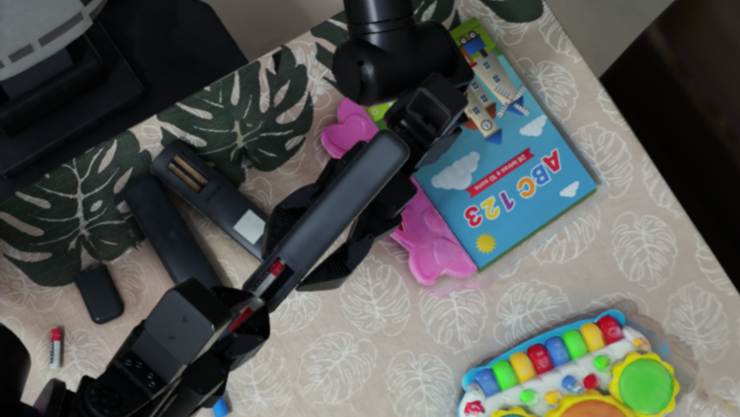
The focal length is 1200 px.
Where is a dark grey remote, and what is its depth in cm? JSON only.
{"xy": [151, 197], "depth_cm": 135.3}
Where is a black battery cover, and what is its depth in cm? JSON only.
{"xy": [112, 308], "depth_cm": 133.8}
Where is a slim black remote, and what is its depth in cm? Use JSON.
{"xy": [386, 160], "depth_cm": 110.6}
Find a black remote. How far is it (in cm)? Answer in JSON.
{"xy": [237, 226], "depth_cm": 136.2}
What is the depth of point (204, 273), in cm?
134.4
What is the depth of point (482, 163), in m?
1.408
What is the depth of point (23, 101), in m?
1.750
